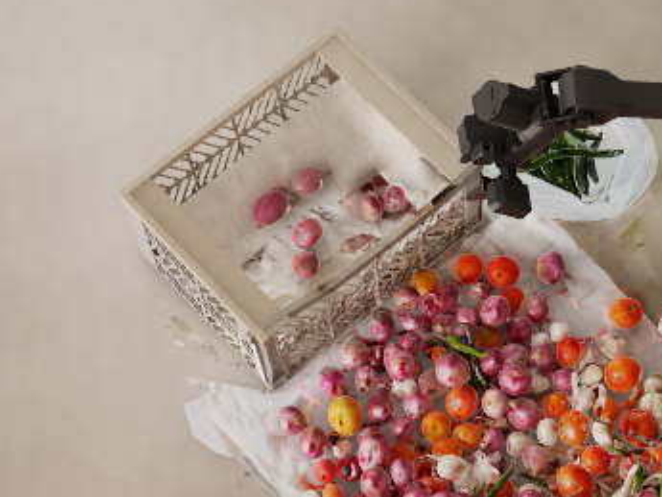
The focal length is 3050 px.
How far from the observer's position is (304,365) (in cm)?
442.9

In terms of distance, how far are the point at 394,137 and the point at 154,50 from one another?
417 millimetres

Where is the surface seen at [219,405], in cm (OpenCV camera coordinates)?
(-16.1, 22.8, 441.7)

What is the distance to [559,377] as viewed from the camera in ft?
14.320

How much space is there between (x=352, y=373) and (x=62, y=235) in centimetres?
49.4

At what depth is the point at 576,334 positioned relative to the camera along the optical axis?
4.426m

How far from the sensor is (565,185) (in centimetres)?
451.3

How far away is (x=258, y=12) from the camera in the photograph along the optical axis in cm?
468.7

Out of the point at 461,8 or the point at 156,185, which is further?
the point at 461,8

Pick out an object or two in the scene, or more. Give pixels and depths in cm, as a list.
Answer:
- grey plastic basket [198,248]: 430.5 cm

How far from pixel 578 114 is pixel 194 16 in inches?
35.64

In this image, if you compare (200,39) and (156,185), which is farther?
(200,39)

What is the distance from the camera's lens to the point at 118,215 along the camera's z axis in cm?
456.1

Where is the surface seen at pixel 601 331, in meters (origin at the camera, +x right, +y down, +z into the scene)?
(0.393, 0.120, 4.428)

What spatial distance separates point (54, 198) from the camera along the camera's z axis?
4580 millimetres

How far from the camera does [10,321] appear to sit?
4502 millimetres

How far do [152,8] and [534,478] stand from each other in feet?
3.198
